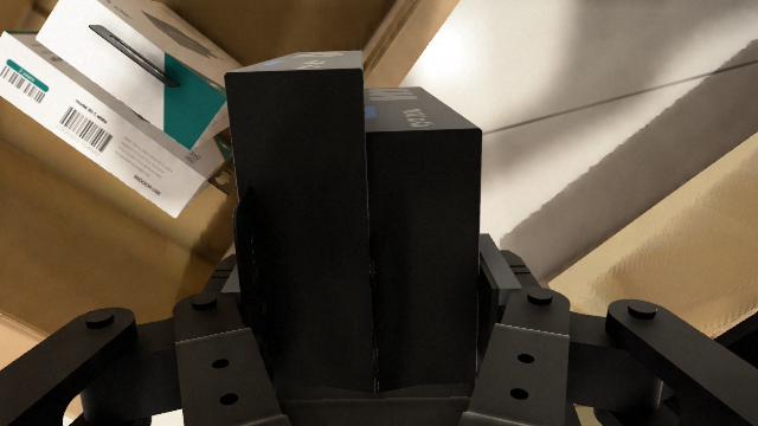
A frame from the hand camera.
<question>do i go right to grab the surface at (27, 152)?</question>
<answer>no</answer>
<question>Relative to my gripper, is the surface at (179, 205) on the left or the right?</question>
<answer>left</answer>
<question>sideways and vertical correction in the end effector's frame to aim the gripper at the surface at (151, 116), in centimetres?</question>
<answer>12.2 cm to the left; 1.7 cm up</answer>
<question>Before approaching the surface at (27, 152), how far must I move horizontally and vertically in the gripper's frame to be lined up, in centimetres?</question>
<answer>28.5 cm to the left; 3.4 cm down</answer>
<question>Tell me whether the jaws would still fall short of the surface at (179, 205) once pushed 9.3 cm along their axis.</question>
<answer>yes</answer>
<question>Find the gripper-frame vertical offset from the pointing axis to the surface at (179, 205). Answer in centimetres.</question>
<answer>5.1 cm down</answer>
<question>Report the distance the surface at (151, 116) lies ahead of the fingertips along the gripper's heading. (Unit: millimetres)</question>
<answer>171 mm</answer>
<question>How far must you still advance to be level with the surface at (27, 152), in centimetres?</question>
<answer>31.8 cm</answer>
